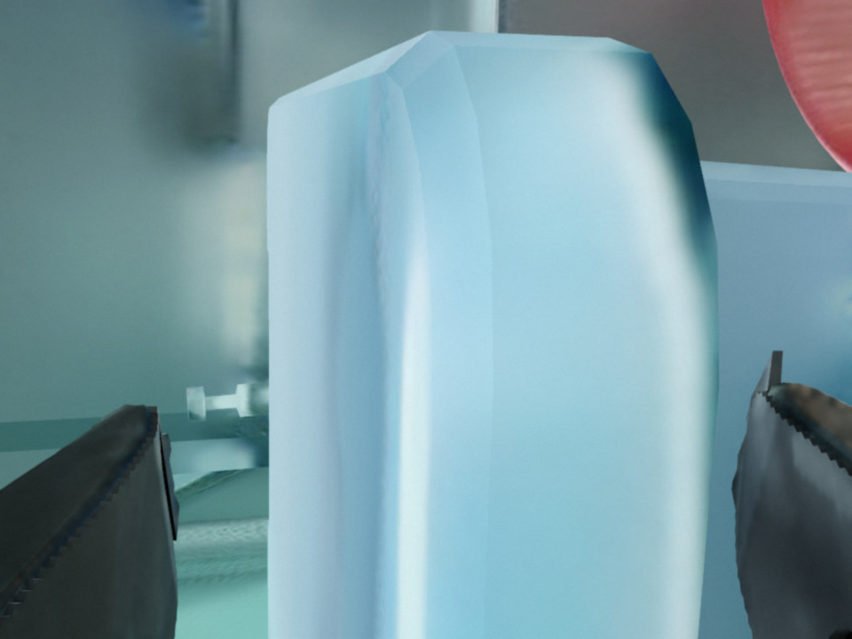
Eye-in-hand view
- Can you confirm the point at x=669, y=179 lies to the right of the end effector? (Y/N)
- Y
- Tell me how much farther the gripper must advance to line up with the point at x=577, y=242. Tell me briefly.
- About 0.010 meters.
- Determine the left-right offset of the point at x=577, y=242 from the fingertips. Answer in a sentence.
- It's 0.009 meters to the right.
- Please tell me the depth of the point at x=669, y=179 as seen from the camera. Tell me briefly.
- About 0.085 meters.
